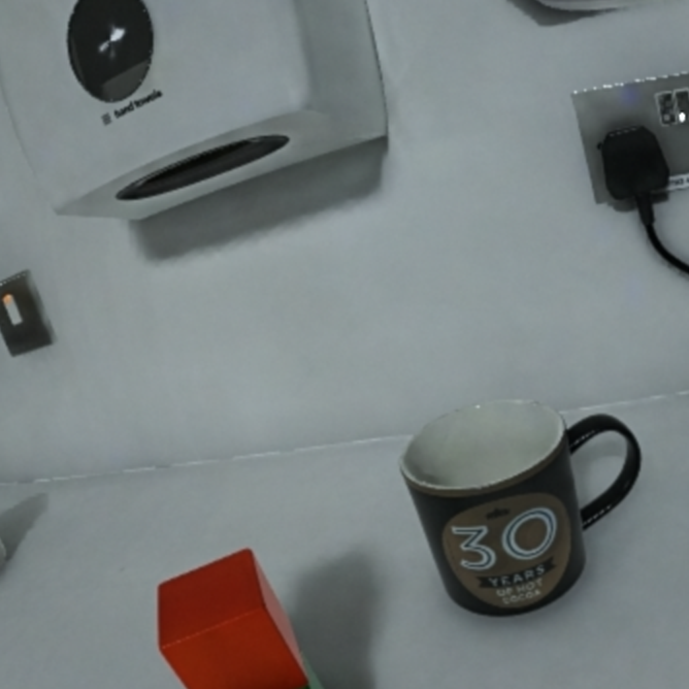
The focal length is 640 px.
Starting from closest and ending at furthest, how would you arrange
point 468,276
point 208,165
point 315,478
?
point 208,165
point 468,276
point 315,478

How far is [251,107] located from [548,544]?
0.976ft

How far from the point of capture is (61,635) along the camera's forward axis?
1.412 feet

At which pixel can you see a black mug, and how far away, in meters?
(493, 451), 0.374 meters

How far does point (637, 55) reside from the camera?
38.6 centimetres

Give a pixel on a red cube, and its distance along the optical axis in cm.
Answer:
[214,658], 23.9 cm

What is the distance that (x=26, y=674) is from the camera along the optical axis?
39.4 centimetres

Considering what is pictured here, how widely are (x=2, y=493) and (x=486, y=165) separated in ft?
2.409

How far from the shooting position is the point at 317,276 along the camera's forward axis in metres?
0.533

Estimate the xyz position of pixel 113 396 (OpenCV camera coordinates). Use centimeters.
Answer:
(-25.1, 5.4, 66.5)

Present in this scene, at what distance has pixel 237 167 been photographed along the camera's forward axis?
0.470 m

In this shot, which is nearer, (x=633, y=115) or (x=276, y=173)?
(x=633, y=115)

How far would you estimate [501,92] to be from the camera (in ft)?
1.409

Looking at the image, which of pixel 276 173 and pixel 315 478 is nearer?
pixel 276 173

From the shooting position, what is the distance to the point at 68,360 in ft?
2.189

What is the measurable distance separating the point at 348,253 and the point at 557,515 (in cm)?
28.8

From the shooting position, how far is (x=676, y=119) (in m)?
0.392

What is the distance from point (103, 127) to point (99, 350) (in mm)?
309

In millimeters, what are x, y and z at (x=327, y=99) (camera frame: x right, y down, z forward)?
(-14, -153, 383)
